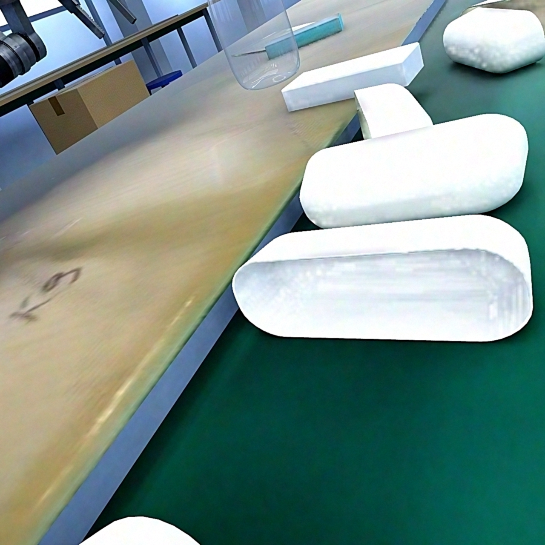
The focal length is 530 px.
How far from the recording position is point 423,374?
0.17 m

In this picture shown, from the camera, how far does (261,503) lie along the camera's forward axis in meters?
0.15

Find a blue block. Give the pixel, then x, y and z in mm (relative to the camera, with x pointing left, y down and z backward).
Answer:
[319,32], at (-62, -321, -706)

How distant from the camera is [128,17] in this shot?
91.2cm

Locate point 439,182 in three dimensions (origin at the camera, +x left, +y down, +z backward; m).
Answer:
(-0.073, -0.040, -0.231)

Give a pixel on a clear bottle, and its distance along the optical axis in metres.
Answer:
(258, 67), 0.542 metres

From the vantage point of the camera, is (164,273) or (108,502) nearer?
(108,502)

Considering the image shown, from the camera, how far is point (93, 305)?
0.26m

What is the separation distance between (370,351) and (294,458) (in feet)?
0.16

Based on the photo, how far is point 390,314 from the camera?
8.04 inches

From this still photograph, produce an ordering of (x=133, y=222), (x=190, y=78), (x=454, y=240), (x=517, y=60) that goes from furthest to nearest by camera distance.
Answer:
(x=190, y=78) → (x=517, y=60) → (x=133, y=222) → (x=454, y=240)

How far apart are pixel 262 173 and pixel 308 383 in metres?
0.18

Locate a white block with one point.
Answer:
(341,74)

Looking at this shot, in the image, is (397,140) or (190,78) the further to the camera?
(190,78)

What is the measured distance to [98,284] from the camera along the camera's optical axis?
11.18 inches

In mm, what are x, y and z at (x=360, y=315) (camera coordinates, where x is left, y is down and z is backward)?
(-35, 17, -211)

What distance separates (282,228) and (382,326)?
110 millimetres

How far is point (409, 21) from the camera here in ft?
1.94

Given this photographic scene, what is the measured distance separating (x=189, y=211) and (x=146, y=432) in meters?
0.17

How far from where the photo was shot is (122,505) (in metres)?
0.17
